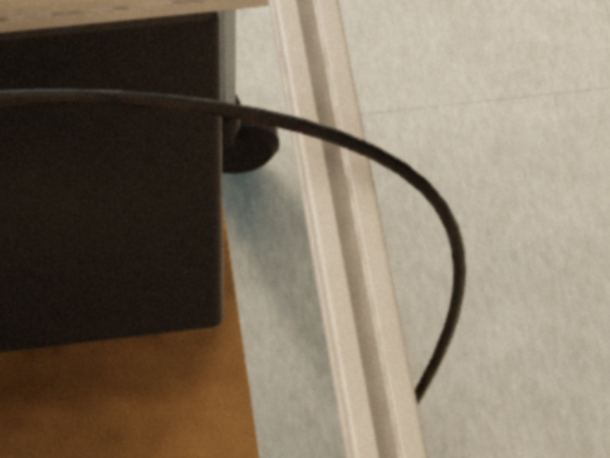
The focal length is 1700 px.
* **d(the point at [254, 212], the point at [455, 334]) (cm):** 15.1
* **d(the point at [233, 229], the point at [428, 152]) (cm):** 14.0
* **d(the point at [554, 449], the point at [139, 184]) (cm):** 39.9
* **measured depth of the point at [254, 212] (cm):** 108.8
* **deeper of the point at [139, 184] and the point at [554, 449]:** point at [554, 449]
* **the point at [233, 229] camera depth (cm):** 108.1
